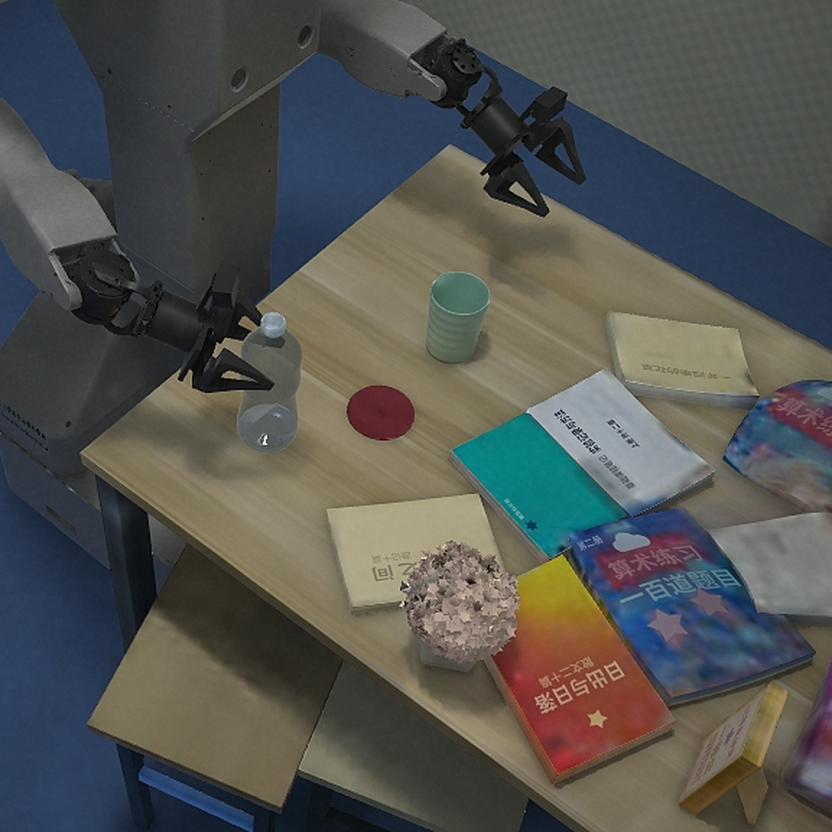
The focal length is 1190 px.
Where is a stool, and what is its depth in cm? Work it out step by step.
Location: (228, 711)
Edge pixels: (121, 661), (300, 761)
Apparent size = √((300 - 121)² + (761 - 661)²) = 205 px
Physical size ≈ 28.3 cm
Distance from the camera = focal length × physical size / apparent size = 1190 × 28.3 / 205 = 164.3 cm
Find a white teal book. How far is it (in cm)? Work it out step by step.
Location: (634, 481)
Edge pixels: (570, 387), (677, 500)
Apparent size = √((677 - 570)² + (500 - 387)²) = 156 px
Physical size ≈ 20.8 cm
Distance from the camera = focal length × physical size / apparent size = 1190 × 20.8 / 156 = 158.7 cm
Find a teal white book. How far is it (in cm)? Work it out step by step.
Location: (509, 458)
Edge pixels: (487, 432), (577, 532)
Apparent size = √((577 - 487)² + (532 - 432)²) = 135 px
Physical size ≈ 17.8 cm
Distance from the camera = focal length × physical size / apparent size = 1190 × 17.8 / 135 = 156.9 cm
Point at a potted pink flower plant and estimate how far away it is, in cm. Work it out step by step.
Location: (467, 611)
Edge pixels: (440, 544), (483, 658)
Apparent size = √((483 - 440)² + (658 - 544)²) = 122 px
Physical size ≈ 12.7 cm
Distance from the camera = focal length × physical size / apparent size = 1190 × 12.7 / 122 = 123.9 cm
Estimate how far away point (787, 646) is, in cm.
136.4
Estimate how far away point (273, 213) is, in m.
1.749
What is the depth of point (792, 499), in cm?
150.7
